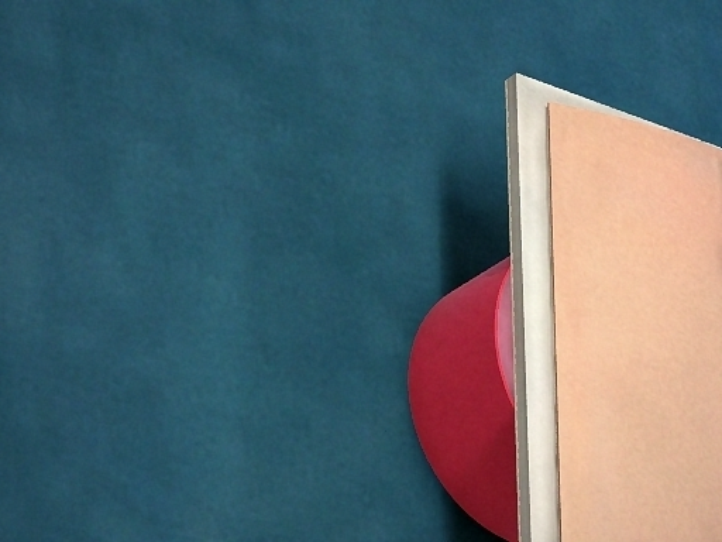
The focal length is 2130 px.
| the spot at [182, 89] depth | 68.1 centimeters |
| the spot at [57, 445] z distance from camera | 60.7 centimeters |
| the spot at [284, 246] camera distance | 68.1 centimeters |
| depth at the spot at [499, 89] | 76.3 centimeters |
